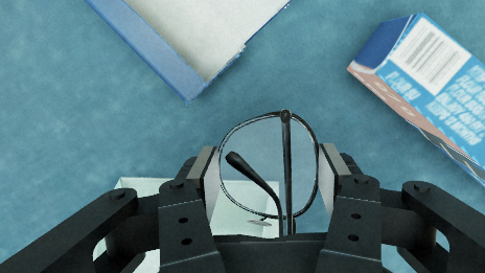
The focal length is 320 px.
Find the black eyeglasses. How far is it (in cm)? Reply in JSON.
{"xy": [271, 149], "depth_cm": 15.4}
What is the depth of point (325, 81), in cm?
24.0
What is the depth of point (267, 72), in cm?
23.7
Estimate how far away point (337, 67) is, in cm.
23.8
